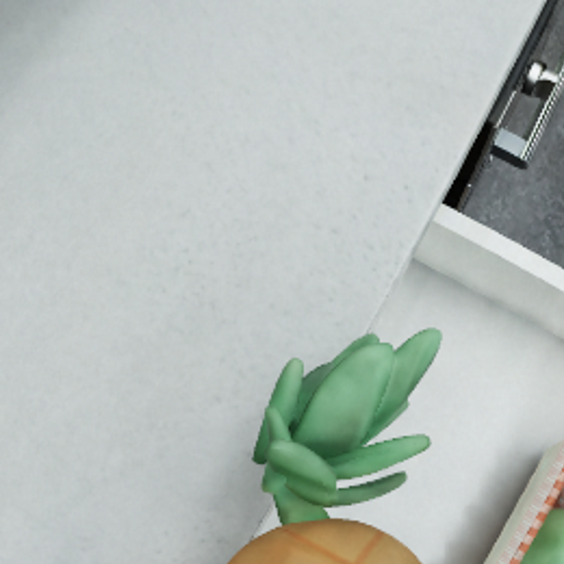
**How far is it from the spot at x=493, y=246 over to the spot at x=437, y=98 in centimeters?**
10.0

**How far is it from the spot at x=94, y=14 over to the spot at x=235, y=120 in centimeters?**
14.3

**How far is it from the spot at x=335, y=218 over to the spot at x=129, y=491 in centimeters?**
17.1

